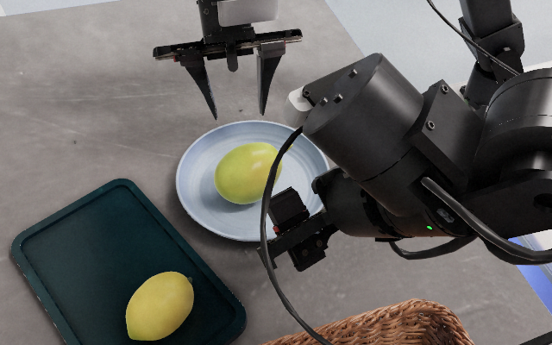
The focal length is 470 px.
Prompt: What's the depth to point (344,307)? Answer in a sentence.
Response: From the viewpoint of this photo, point (344,307) is 20.4 inches away.

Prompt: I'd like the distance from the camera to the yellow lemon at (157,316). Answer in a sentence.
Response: In this image, the depth of the yellow lemon at (157,316) is roughly 17.7 inches.

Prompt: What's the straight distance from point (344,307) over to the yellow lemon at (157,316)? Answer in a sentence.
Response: Point (344,307) and the yellow lemon at (157,316) are 7.9 inches apart.

